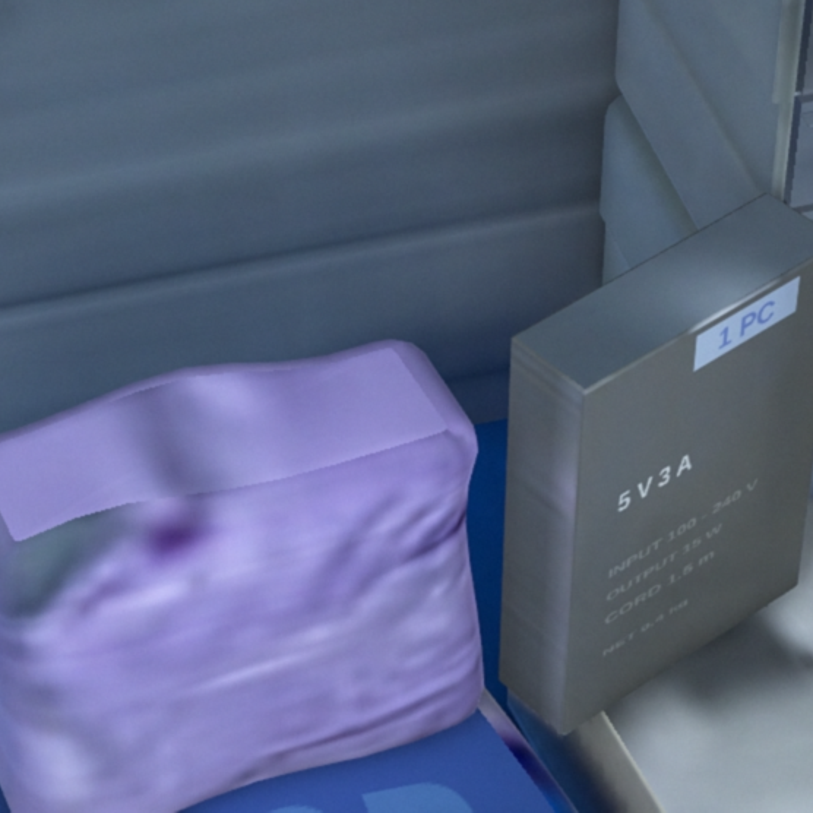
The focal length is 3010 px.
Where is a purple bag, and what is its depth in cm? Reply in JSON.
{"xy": [239, 544], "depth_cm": 109.5}
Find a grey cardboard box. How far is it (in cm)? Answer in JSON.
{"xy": [614, 527], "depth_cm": 113.4}
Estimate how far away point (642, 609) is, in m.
1.180
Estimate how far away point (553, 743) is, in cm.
127.4
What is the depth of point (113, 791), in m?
1.151
